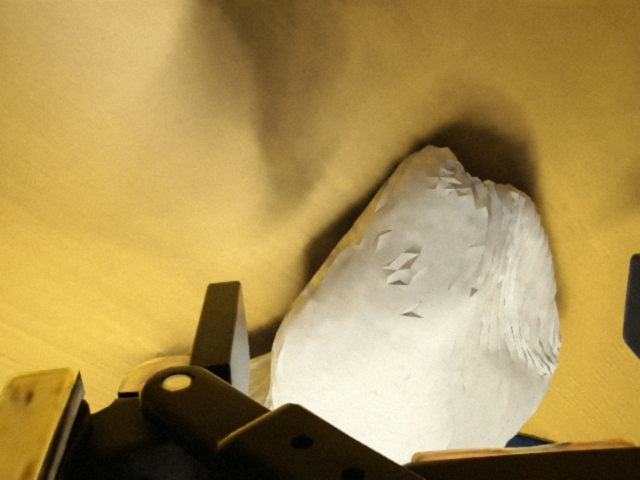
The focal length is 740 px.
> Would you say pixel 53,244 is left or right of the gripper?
Left
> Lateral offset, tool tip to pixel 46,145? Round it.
Left 3 in
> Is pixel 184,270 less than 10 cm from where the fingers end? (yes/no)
Yes
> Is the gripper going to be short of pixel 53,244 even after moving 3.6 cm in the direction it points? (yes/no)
No
